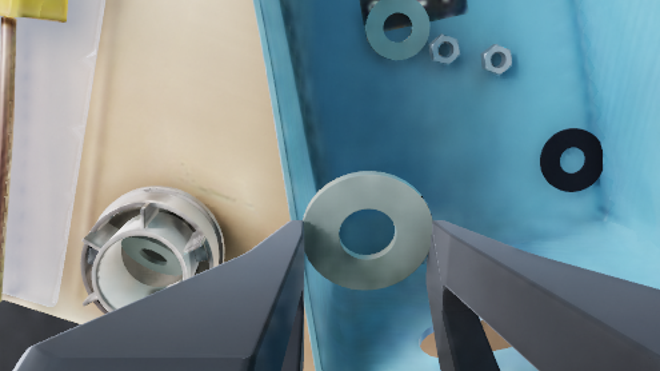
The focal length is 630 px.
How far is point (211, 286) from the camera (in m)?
0.069
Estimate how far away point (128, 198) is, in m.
0.231
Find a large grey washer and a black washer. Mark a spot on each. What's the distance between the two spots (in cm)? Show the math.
Large grey washer: pixel (320, 234), depth ≈ 12.1 cm
Black washer: pixel (592, 152), depth ≈ 23.6 cm
Difference across the image ≈ 10.5 cm
Depth difference = 23.6 − 12.1 = 11.5 cm
Straight-line distance = √(difference across the image² + depth difference²) = √(10.5² + 11.5²) = 15.6 cm
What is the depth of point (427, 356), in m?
0.183
